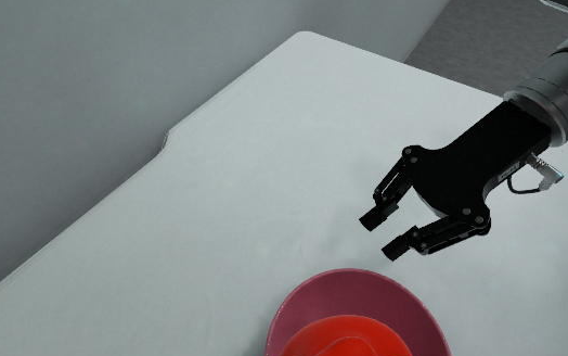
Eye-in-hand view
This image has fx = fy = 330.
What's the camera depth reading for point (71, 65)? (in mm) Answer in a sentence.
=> Point (71, 65) sits 353 millimetres from the camera.
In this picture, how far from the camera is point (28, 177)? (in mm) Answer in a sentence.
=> Point (28, 177) lies at roughly 364 millimetres from the camera.
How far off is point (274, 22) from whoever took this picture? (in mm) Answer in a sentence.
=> In this image, the depth of point (274, 22) is roughly 638 millimetres.
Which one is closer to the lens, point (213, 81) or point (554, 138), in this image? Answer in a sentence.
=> Of point (213, 81) and point (554, 138), the shallower in depth is point (554, 138).
